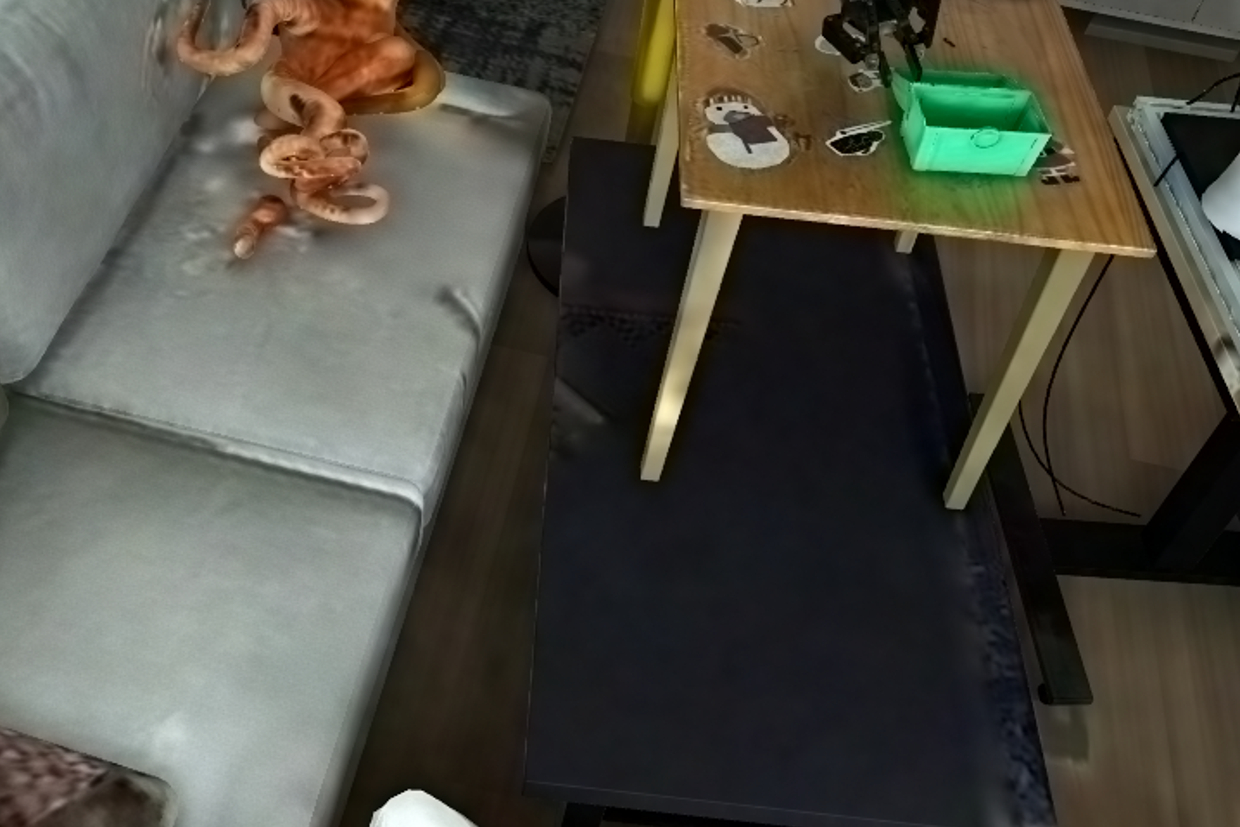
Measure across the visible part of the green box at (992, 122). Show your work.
Real size ≈ 15.0 cm
Opposite edges: (903, 118), (1047, 126)
Apparent size = √((1047 - 903)² + (126 - 118)²) = 144 px
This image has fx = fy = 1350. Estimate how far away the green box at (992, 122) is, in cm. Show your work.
Distance from the camera = focal length · real size / apparent size = 1350 · 15.0 / 144 = 140.6 cm
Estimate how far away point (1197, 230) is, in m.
1.733
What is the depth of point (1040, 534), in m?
2.261
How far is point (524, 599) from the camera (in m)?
2.174
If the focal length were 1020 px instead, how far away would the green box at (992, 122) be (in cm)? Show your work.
Distance from the camera = focal length · real size / apparent size = 1020 · 15.0 / 144 = 106.2 cm
